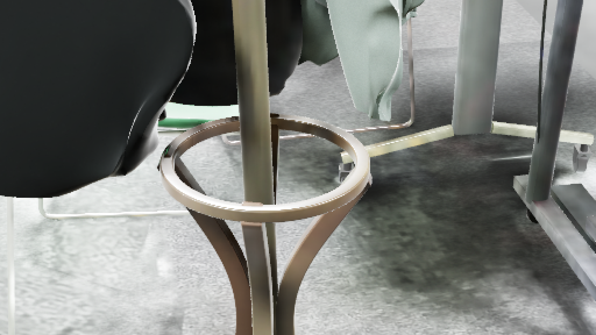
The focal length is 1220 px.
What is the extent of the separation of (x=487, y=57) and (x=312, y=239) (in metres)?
1.02

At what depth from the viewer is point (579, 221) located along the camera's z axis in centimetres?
242.6

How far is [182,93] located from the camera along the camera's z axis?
5.557ft

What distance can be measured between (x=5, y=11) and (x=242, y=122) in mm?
328

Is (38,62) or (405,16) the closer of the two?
(38,62)

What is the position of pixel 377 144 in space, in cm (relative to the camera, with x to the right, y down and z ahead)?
(17.1, -4.9, 260.3)

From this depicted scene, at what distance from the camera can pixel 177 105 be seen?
6.765 feet

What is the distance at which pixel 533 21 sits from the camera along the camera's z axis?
3.57m

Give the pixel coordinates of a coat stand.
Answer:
(268, 312)

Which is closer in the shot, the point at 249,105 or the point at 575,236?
the point at 249,105

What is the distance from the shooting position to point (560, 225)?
2361 millimetres

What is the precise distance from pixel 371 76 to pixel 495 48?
101.9 centimetres

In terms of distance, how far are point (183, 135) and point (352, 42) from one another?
0.903 feet

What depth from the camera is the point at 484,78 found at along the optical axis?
255.0 cm

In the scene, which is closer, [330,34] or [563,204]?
[330,34]

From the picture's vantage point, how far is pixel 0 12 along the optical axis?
144.8 centimetres

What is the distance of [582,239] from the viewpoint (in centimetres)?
231.6

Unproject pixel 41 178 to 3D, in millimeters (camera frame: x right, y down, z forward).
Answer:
(-330, 14, 1561)
